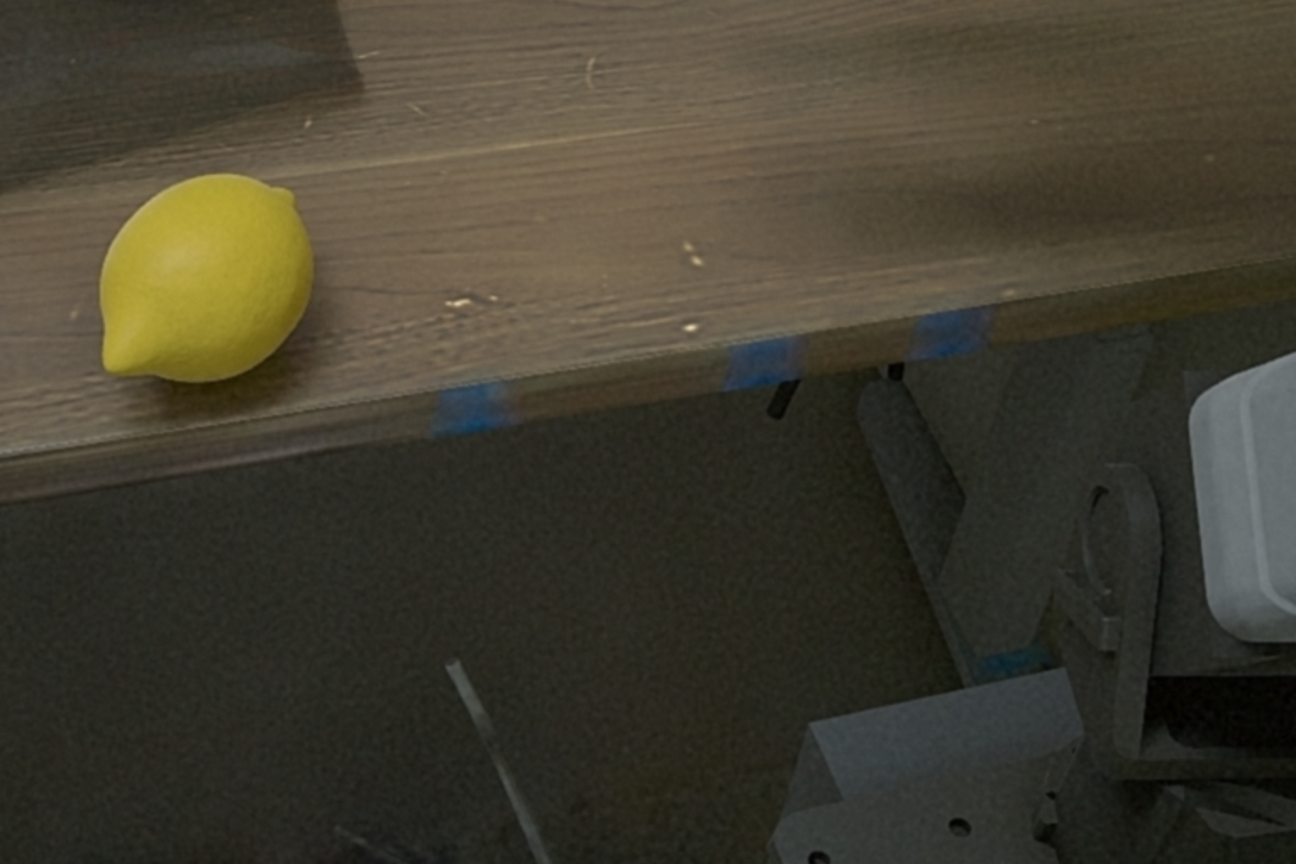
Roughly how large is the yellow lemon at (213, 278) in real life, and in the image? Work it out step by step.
True size ≈ 6.5 cm
Edges: (100, 278), (313, 278)
Size in pixels = 313 − 100 = 213 px
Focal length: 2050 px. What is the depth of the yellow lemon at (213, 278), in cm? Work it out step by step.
Depth = focal length × true size / size in pixels = 2050 × 6.5 / 213 = 62.6 cm
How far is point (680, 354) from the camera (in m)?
0.68
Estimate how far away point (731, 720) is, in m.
1.62
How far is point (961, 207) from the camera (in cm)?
73.4
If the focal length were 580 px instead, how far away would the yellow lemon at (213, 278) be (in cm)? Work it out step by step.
Depth = focal length × true size / size in pixels = 580 × 6.5 / 213 = 17.7 cm
